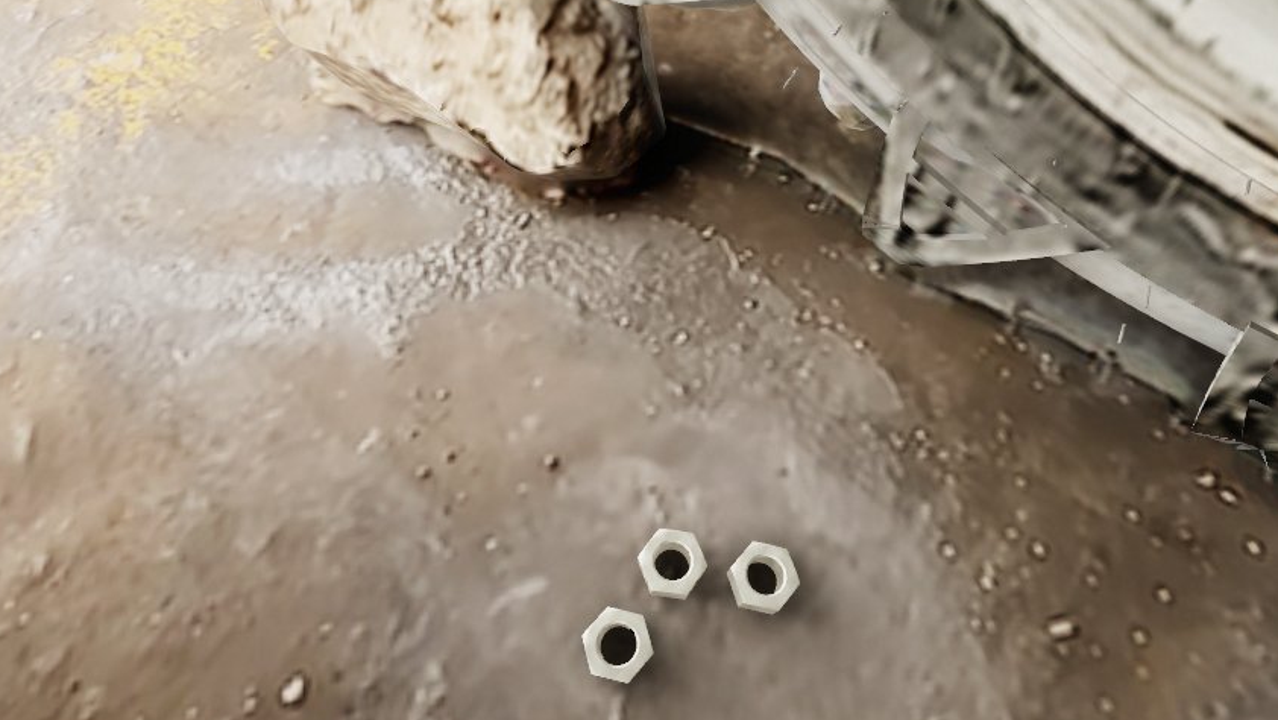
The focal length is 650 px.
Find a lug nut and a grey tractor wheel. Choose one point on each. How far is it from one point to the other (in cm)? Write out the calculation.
Lug nut: pixel (656, 584), depth ≈ 20.6 cm
Grey tractor wheel: pixel (1183, 225), depth ≈ 18.9 cm
Offset in the image plane ≈ 18.8 cm
Depth offset = 20.6 - 18.9 = 1.7 cm
Total distance = sqrt(offset in the image plane^2 + depth offset^2) = sqrt(18.8^2 + 1.7^2) = 18.9 cm
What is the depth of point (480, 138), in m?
0.263
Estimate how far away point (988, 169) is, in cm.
20.4
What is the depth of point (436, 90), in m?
0.258
